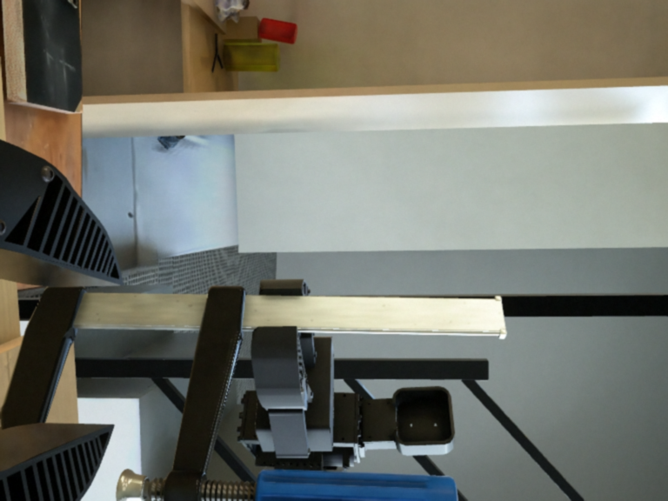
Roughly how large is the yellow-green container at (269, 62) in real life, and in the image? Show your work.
True span: about 15.1 cm
Opposite edges: (222, 56), (280, 58)
Span in the image = sqrt((280 - 222)^2 + (58 - 56)^2) = 58 px
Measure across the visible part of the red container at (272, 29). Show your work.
True span: about 9.9 cm
Opposite edges: (259, 27), (297, 34)
Span in the image = sqrt((297 - 259)^2 + (34 - 27)^2) = 39 px
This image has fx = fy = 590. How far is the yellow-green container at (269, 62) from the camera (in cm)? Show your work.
Distance from the camera = focal length * true span / span in the image = 590 * 15.1 / 58 = 153.6 cm
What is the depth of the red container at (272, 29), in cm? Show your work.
Distance from the camera = focal length * true span / span in the image = 590 * 9.9 / 39 = 149.8 cm
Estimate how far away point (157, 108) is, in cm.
128.7
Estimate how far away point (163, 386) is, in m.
1.477
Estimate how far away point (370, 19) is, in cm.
166.8
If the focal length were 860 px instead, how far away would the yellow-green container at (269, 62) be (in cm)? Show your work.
Distance from the camera = focal length * true span / span in the image = 860 * 15.1 / 58 = 223.9 cm
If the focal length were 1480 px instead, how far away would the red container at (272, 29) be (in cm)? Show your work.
Distance from the camera = focal length * true span / span in the image = 1480 * 9.9 / 39 = 375.7 cm
